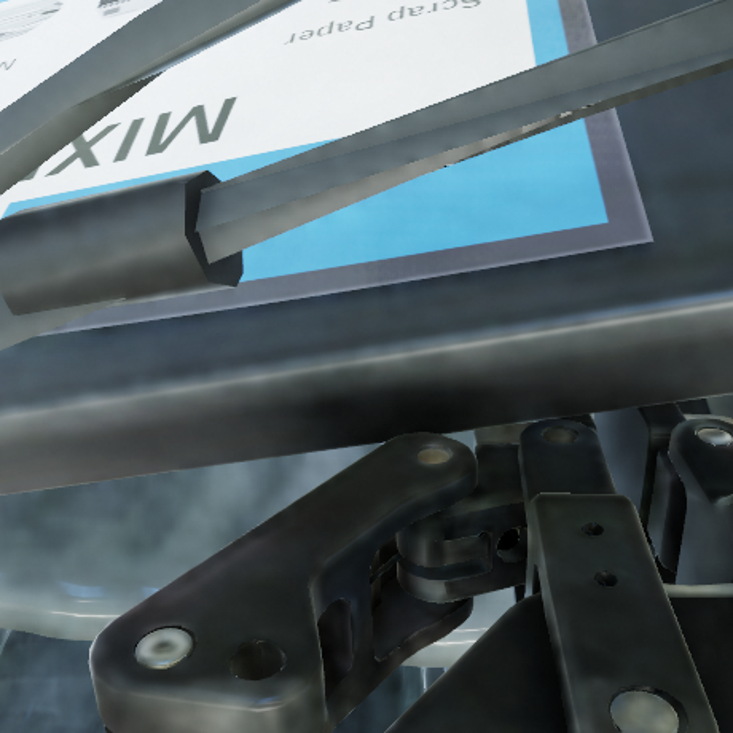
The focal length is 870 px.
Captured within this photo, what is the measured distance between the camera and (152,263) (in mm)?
68

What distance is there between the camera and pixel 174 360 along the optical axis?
0.450 ft

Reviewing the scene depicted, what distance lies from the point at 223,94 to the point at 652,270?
0.368ft

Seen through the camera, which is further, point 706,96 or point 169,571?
point 169,571

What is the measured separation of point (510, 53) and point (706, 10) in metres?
0.13

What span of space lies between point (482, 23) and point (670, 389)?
0.10 meters

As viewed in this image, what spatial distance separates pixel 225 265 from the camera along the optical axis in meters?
0.07

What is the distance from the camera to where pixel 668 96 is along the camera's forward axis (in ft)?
0.50

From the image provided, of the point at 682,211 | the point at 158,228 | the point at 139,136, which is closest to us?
the point at 158,228

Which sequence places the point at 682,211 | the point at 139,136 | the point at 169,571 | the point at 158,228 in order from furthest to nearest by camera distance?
the point at 169,571 > the point at 139,136 > the point at 682,211 > the point at 158,228

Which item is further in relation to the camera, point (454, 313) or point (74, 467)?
point (74, 467)

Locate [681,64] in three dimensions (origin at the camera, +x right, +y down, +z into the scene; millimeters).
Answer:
(19, -19, 54)

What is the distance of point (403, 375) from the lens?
0.422ft

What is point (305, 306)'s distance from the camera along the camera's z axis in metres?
0.14

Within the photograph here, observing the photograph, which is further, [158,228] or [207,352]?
[207,352]

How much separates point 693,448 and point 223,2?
88 mm

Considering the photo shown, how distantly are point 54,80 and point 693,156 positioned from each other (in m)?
0.10

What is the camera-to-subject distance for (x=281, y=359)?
0.13 meters

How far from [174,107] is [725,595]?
15.5cm

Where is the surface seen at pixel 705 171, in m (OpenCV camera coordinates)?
(0.053, -0.031, 0.135)

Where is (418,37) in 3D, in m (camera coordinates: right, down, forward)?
(0.011, -0.071, 0.191)

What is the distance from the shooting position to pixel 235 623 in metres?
0.09

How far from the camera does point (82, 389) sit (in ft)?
0.45
